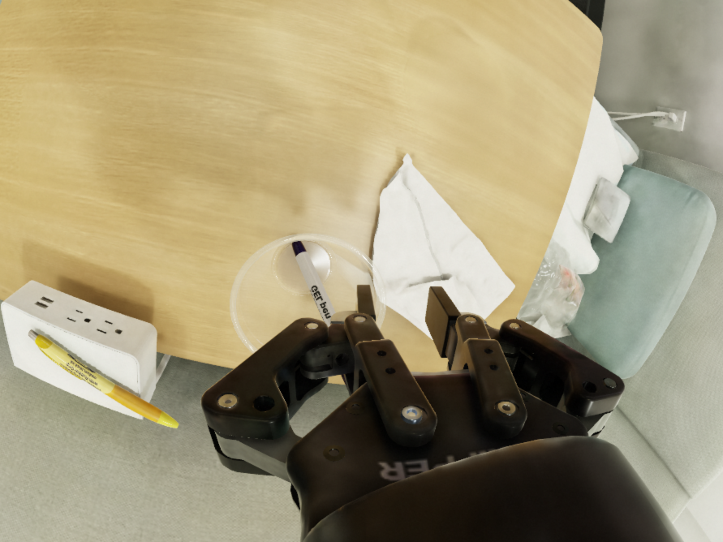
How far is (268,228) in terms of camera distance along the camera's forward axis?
0.810 ft

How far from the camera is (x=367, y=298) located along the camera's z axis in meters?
0.150

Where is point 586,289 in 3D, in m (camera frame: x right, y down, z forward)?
(0.578, 0.049, 0.690)

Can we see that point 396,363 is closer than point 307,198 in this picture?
Yes

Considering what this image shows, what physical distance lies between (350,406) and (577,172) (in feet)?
2.344

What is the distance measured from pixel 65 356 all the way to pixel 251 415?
0.670ft

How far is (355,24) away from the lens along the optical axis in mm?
197

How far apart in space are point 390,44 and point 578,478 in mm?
271

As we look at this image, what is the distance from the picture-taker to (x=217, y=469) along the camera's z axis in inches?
10.34

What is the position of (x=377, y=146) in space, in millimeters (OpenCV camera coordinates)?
(13, -97, 240)

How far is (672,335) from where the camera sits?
492mm

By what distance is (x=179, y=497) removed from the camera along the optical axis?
0.708ft

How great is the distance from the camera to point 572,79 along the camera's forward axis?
24.4cm

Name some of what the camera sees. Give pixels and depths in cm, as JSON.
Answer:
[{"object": "yellow pen", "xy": [118, 394], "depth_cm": 17.3}, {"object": "grey box", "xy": [605, 193], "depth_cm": 58.3}, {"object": "gel pen", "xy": [323, 301], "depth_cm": 22.3}]

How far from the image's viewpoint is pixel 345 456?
65mm

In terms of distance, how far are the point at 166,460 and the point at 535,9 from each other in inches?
22.88

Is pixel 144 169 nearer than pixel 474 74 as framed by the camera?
Yes

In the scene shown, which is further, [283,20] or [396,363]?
[283,20]
